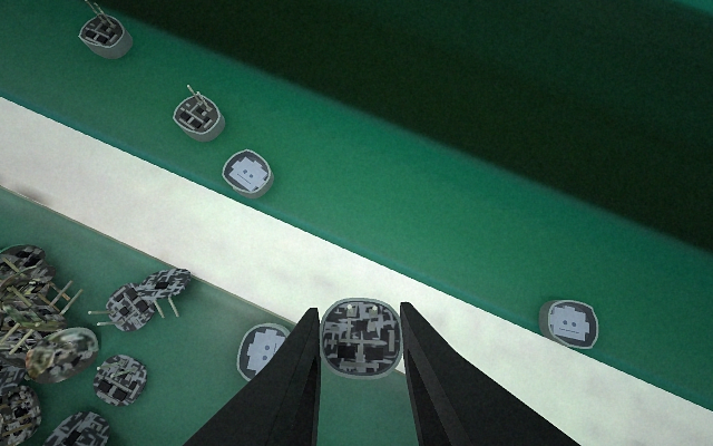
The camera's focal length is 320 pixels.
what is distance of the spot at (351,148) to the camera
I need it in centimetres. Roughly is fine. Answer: 21 centimeters.
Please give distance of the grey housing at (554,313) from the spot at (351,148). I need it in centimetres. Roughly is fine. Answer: 16 centimeters.
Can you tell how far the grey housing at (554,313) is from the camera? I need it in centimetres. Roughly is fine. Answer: 18 centimeters.
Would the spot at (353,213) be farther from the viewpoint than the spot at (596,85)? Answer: No.
